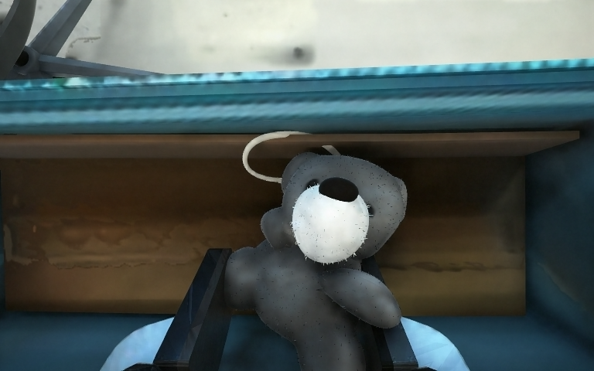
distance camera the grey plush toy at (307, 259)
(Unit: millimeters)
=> Looking through the camera, the grey plush toy at (307, 259) is about 70 mm away.
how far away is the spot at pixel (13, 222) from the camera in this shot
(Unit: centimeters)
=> The distance from the camera to the spot at pixel (13, 222) is 11.8 cm.
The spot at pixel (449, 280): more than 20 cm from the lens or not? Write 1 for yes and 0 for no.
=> 0
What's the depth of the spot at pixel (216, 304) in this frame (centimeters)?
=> The range from the camera to the spot at pixel (216, 304) is 6.8 cm.
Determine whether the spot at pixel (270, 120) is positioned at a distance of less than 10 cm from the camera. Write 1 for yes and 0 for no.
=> 1
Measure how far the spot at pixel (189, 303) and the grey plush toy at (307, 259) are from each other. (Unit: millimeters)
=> The estimated distance from the grey plush toy at (307, 259) to the spot at pixel (189, 303) is 32 mm.
